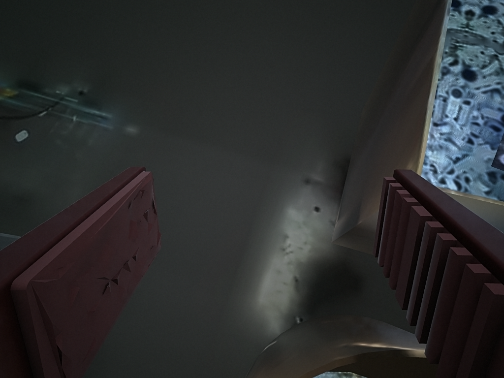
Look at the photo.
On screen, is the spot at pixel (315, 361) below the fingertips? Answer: Yes.
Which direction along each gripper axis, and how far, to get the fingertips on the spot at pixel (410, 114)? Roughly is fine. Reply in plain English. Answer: It's 18 cm right, 3 cm down and 36 cm forward in the gripper's frame.
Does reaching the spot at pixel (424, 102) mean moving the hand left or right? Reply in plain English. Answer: Right!
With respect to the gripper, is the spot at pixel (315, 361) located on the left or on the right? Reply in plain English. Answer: The answer is right.
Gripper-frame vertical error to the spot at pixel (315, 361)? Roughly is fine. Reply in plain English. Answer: Should be 35 cm down.
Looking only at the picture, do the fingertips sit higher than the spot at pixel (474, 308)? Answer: Yes.
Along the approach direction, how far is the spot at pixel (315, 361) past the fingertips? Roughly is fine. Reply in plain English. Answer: Around 26 cm forward.
